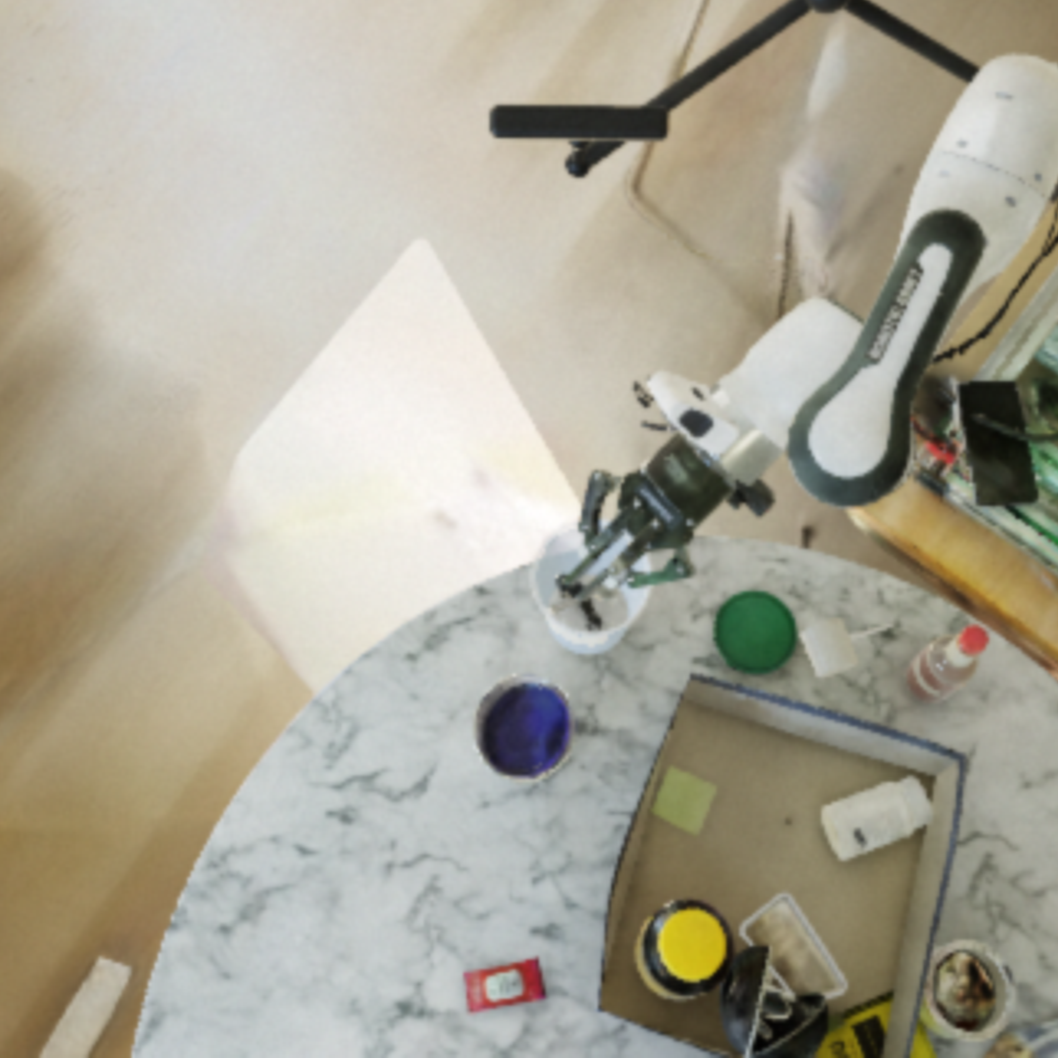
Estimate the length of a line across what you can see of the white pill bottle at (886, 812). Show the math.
Real size ≈ 10.1 cm
Opposite edges: (828, 835), (926, 798)
Size in the image = sqrt((926 - 828)^2 + (835 - 798)^2) = 105 px
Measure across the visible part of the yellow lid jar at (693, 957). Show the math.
Real size ≈ 7.8 cm
Opposite edges: (652, 916), (719, 983)
Size in the image = sqrt((719 - 652)^2 + (983 - 916)^2) = 95 px
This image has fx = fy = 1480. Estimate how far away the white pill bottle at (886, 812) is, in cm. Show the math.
Depth = focal length * real size / size in the image = 1480 * 10.1 / 105 = 142.4 cm
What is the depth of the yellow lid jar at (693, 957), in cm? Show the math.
Depth = focal length * real size / size in the image = 1480 * 7.8 / 95 = 121.5 cm
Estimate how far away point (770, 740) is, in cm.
147.8
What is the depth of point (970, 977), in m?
1.35
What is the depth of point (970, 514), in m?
1.62
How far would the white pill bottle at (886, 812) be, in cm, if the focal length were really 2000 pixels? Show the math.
Depth = focal length * real size / size in the image = 2000 * 10.1 / 105 = 192.4 cm
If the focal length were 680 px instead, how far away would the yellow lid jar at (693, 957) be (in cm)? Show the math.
Depth = focal length * real size / size in the image = 680 * 7.8 / 95 = 55.8 cm
